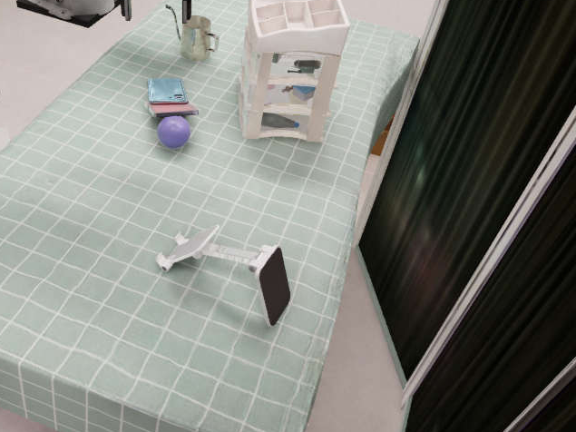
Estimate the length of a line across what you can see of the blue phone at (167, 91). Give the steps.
Physical size ≈ 7.5 cm
Endpoints: (147, 91), (185, 91)
Size in the image = 185 − 147 = 38 px
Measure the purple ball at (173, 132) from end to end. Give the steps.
Physical size ≈ 6.1 cm
Endpoints: (156, 132), (190, 132)
Size in the image = 190 − 156 = 34 px
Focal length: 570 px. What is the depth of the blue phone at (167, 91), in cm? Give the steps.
Distance = focal length × physical size ÷ size in the image = 570 × 7.5 ÷ 38 = 112.5 cm
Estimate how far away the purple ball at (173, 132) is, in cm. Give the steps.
Distance = focal length × physical size ÷ size in the image = 570 × 6.1 ÷ 34 = 102.3 cm
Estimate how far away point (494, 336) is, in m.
0.94
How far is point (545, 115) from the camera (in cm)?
99.4
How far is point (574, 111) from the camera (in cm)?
91.4
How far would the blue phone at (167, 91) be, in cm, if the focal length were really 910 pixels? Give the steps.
Distance = focal length × physical size ÷ size in the image = 910 × 7.5 ÷ 38 = 179.6 cm
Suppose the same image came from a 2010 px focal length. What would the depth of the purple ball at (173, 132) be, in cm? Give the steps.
Distance = focal length × physical size ÷ size in the image = 2010 × 6.1 ÷ 34 = 360.6 cm
